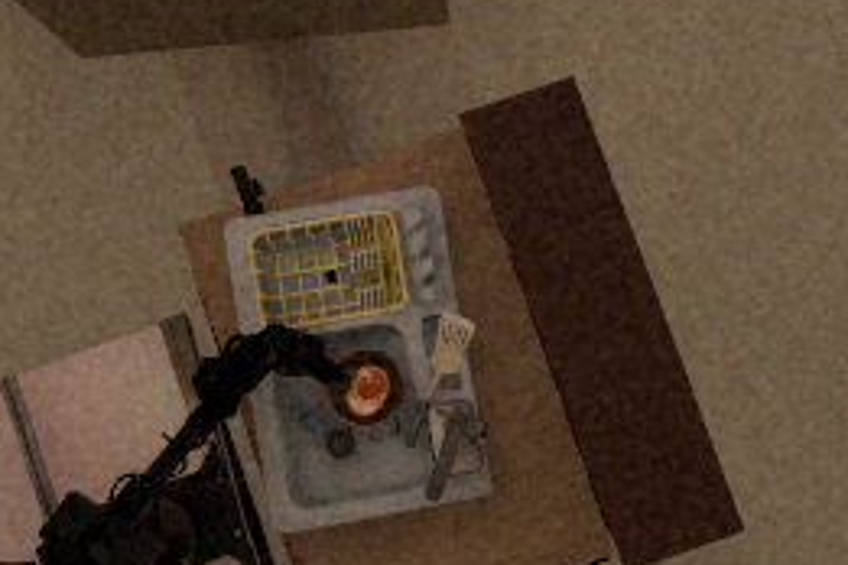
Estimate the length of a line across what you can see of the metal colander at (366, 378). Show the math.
Real size ≈ 9.9 cm
Edge pixels: (343, 421), (382, 351)
Size in pixels = √((382 − 343)² + (421 − 351)²) = 80 px
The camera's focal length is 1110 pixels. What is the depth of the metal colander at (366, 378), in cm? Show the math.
Depth = focal length × real size / size in pixels = 1110 × 9.9 / 80 = 137.4 cm
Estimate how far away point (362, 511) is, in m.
1.339
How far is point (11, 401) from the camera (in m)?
1.462
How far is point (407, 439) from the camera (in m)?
1.344
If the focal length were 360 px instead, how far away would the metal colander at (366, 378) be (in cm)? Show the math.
Depth = focal length × real size / size in pixels = 360 × 9.9 / 80 = 44.5 cm
